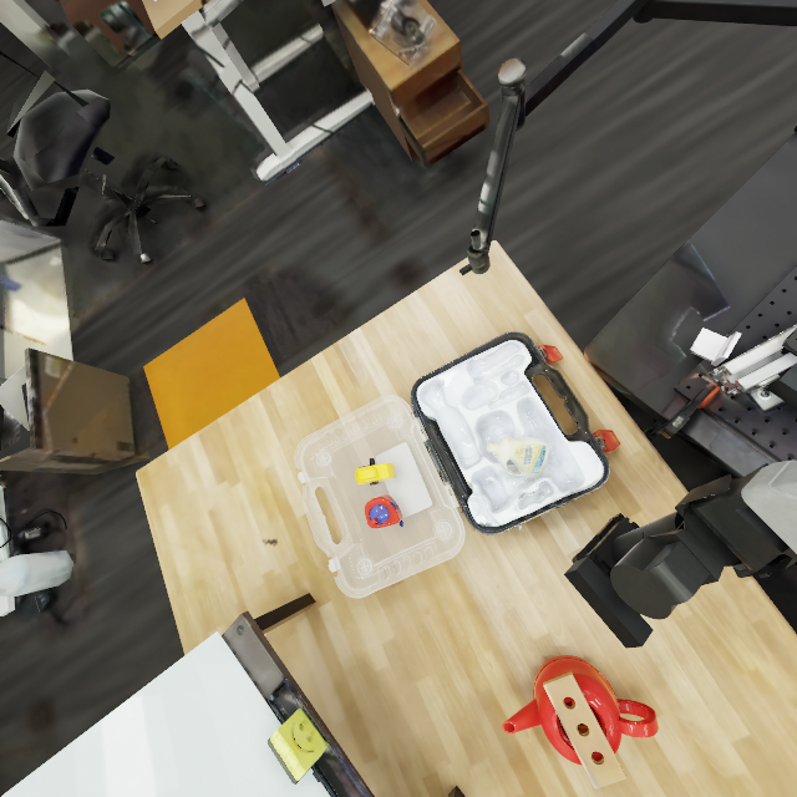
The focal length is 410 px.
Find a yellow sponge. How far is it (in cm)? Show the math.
Position in the image: (299, 740)
Opposite edges: (278, 727), (313, 764)
Size in the image = √((313 − 278)² + (764 − 727)²) = 51 px
True size ≈ 5.3 cm
Distance from the camera = focal length × true size ÷ size in the image = 410 × 5.3 ÷ 51 = 42.6 cm
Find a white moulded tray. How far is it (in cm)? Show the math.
Position in the image: (466, 419)
Opposite edges: (473, 356), (544, 505)
Size in the image = √((544 − 473)² + (505 − 356)²) = 165 px
True size ≈ 26.3 cm
Distance from the camera = focal length × true size ÷ size in the image = 410 × 26.3 ÷ 165 = 65.4 cm
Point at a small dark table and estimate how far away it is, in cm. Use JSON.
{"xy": [249, 645], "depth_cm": 53.2}
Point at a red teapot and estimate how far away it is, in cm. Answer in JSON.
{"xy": [600, 686], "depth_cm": 52.4}
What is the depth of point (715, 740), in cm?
53.2
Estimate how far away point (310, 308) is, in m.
1.74
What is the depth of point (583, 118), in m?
1.58
